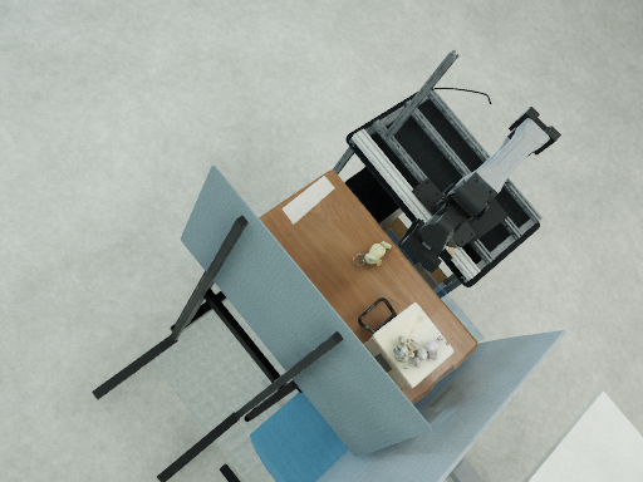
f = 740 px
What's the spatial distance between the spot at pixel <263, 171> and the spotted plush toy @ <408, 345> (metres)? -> About 1.17 metres.
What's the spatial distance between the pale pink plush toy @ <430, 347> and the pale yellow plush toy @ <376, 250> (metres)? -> About 0.30 metres.
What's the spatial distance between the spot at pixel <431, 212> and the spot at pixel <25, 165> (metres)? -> About 1.31 metres.
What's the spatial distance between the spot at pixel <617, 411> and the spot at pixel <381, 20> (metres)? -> About 1.92 metres.
